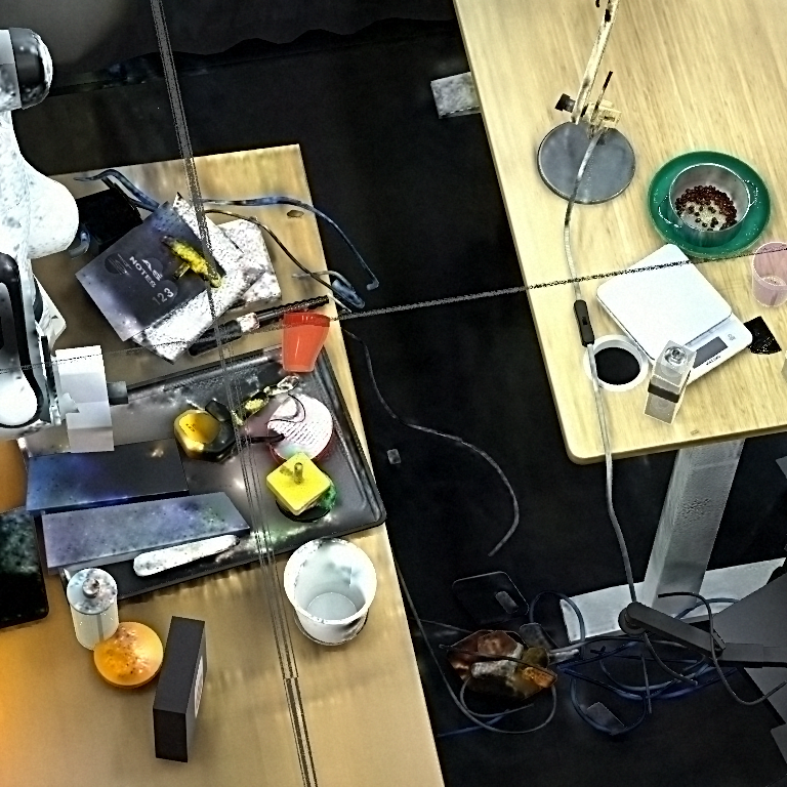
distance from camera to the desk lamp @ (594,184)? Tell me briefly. About 4.34m from the camera.
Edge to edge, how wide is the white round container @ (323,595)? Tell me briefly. Looks like 0.13m.
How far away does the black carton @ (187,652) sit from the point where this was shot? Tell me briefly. 3.88m.
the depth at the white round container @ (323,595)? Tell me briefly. 4.09m from the camera.
